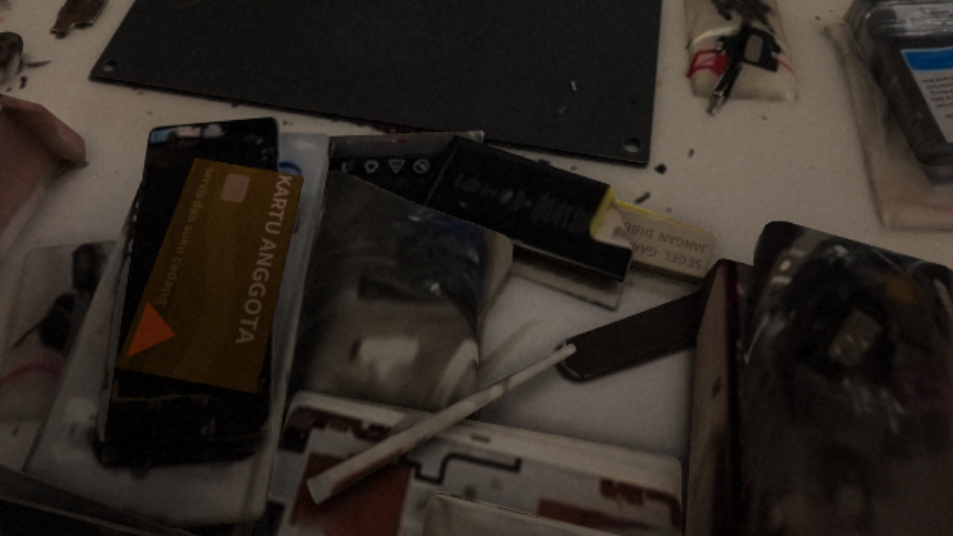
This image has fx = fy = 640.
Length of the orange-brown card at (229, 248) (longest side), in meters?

0.092

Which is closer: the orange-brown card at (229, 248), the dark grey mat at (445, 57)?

orange-brown card

